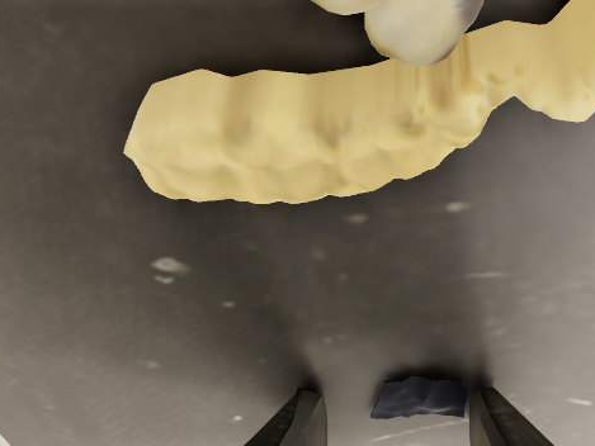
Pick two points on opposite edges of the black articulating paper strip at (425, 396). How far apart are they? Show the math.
Real size ≈ 1.7 cm
Edges: (379, 397), (468, 396)
Apparent size = √((468 − 379)² + (397 − 396)²) = 89 px
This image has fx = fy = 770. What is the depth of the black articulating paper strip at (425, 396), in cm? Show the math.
Distance from the camera = focal length × real size ÷ apparent size = 770 × 1.7 ÷ 89 = 14.7 cm
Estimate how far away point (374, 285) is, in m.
0.123
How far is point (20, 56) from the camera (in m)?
0.093
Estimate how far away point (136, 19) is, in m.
0.088
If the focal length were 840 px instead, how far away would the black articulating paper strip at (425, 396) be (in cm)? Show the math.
Distance from the camera = focal length × real size ÷ apparent size = 840 × 1.7 ÷ 89 = 16.0 cm
